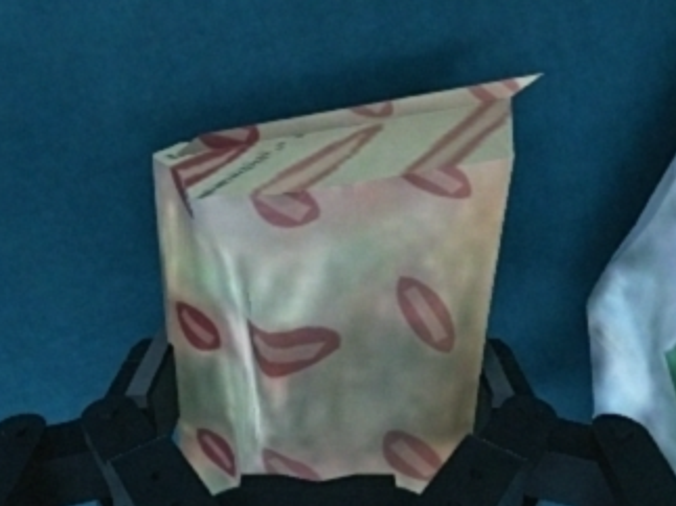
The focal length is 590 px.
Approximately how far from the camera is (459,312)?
0.472 ft

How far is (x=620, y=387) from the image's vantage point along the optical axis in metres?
0.17

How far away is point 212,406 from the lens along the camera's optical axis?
6.35 inches

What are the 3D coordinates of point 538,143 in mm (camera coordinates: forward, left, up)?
(176, -61, 34)

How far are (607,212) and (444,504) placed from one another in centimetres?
11.8

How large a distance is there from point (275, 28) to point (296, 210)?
6.3 centimetres

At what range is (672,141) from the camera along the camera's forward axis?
17.6 cm

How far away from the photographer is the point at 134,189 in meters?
0.18

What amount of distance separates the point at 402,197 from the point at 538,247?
0.08 metres

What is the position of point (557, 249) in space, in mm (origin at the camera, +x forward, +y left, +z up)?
(191, -71, 2)

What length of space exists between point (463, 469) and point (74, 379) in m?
0.15

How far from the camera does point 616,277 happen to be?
17.1 centimetres

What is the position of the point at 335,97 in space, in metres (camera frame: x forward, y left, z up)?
(0.169, 0.000, 0.046)

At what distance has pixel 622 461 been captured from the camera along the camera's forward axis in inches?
4.86

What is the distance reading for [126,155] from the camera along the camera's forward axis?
17.6 cm

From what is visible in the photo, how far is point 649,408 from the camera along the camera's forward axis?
0.16 m
